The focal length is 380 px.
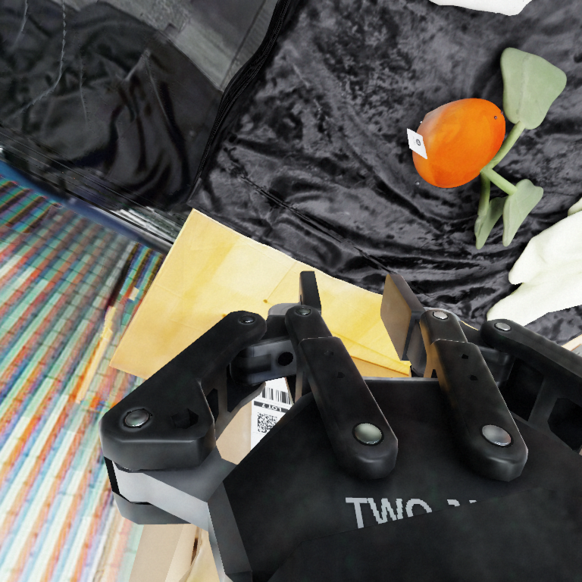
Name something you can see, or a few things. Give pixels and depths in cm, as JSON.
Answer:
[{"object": "orange plushie", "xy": [452, 153], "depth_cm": 33.4}]

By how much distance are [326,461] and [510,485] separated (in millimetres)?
34

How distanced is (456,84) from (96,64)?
111.0 cm

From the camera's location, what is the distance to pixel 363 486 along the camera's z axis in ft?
0.229

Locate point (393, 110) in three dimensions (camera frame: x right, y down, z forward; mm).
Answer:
(102, -179, 376)

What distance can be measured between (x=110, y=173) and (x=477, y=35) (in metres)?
1.216

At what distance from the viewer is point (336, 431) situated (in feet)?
0.246

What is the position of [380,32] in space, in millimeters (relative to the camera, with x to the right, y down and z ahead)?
(79, -230, 339)

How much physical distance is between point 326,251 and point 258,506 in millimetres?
410

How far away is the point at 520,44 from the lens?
348 mm

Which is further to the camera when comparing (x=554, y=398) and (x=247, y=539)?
(x=554, y=398)

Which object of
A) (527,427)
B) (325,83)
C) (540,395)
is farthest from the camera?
(325,83)

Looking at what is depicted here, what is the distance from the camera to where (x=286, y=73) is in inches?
13.87

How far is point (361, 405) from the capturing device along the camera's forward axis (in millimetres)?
81

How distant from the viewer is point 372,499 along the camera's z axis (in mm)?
67

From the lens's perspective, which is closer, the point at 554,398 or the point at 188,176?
the point at 554,398

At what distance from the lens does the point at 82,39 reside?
3.395ft

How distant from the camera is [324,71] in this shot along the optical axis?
35.4 cm
